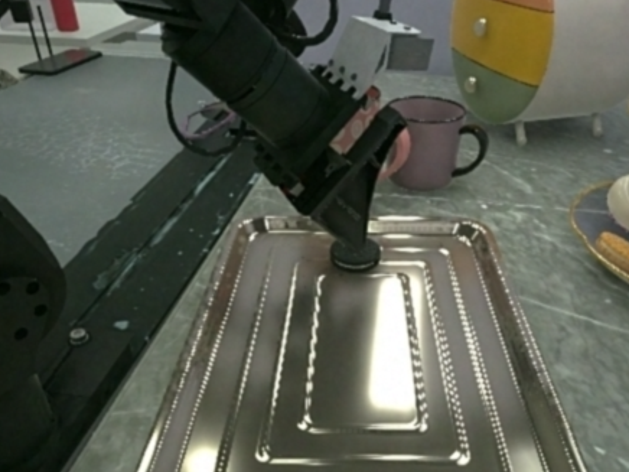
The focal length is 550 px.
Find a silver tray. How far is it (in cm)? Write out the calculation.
Location: (342, 417)
Edge pixels: (166, 388), (558, 394)
Size in pixels = √((558 − 166)² + (394 − 388)²) = 392 px
True size ≈ 25.2 cm
Depth = focal length × true size / size in pixels = 550 × 25.2 / 392 = 35.4 cm
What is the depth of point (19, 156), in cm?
67.6
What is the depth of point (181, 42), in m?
0.331
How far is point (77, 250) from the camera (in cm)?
50.6
